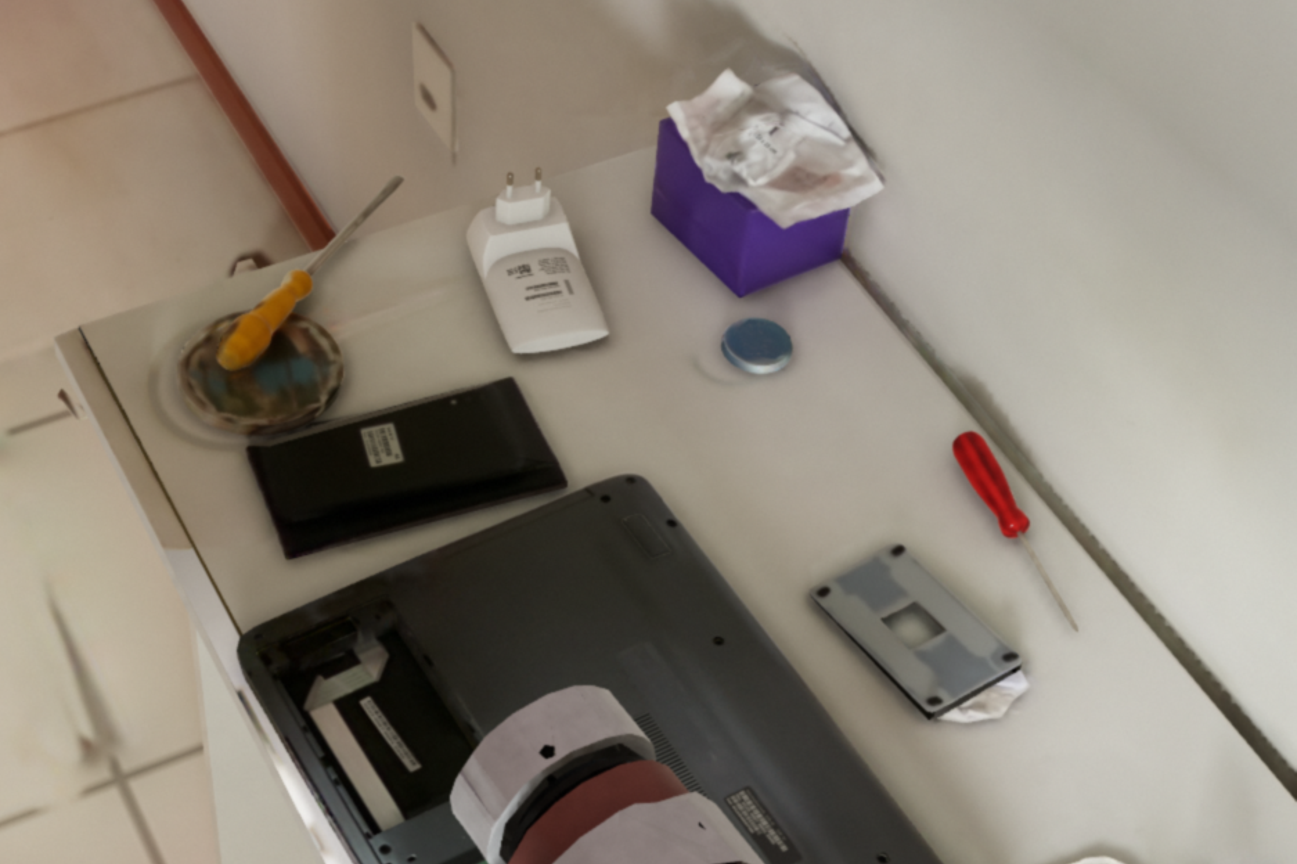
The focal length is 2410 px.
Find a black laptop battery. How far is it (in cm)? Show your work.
Pixel: (461, 457)
Endpoints: (264, 502), (542, 430)
Span in pixels = √((542 - 264)² + (502 - 430)²) = 287 px
Real span ≈ 17.1 cm
Distance = focal length · real span / span in pixels = 2410 · 17.1 / 287 = 143.6 cm
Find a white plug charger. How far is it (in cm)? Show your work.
Pixel: (539, 262)
Endpoints: (502, 192), (561, 348)
Span in pixels = √((561 - 502)² + (348 - 192)²) = 167 px
Real span ≈ 10.5 cm
Distance = focal length · real span / span in pixels = 2410 · 10.5 / 167 = 151.5 cm
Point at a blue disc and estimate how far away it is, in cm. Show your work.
Pixel: (752, 352)
Endpoints: (721, 345), (792, 345)
Span in pixels = 792 - 721 = 71 px
Real span ≈ 4.4 cm
Distance = focal length · real span / span in pixels = 2410 · 4.4 / 71 = 149.4 cm
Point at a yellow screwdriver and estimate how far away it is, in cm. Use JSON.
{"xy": [244, 348], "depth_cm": 143.8}
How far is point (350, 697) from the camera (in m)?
1.297
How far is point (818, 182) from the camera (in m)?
1.464
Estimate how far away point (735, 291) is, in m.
1.513
